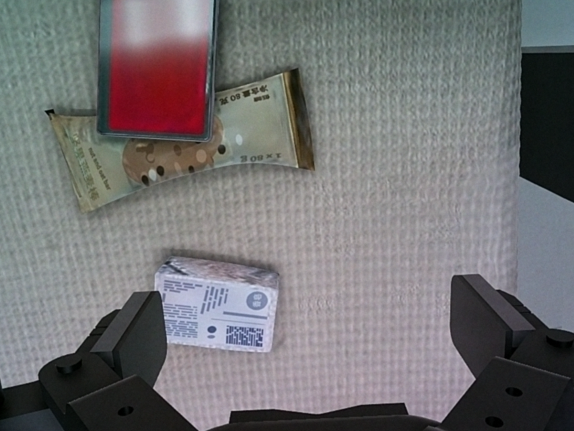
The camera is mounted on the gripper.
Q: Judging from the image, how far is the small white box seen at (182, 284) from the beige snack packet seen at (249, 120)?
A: Around 135 millimetres.
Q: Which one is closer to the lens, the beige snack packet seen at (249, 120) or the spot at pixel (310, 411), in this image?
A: The closer one is the beige snack packet seen at (249, 120).
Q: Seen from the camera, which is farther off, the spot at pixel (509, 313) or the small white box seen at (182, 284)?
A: The small white box seen at (182, 284), I'd say.
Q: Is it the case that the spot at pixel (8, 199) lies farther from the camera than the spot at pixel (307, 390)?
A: No
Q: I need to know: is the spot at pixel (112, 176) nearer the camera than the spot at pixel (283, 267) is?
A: Yes
